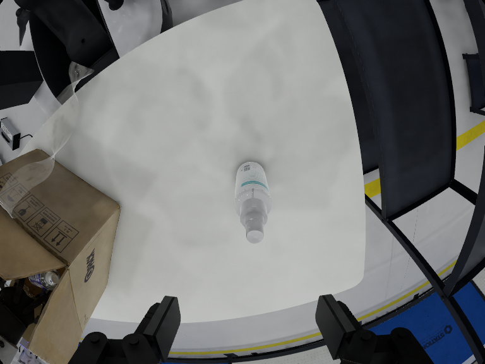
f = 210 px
the white spray bottle at (250, 186) separation from fingertips - 12 centimeters
the surface at (95, 104) separation from fingertips - 33 centimeters
the surface at (211, 289) separation from fingertips - 33 centimeters
the surface at (189, 141) separation from fingertips - 22 centimeters
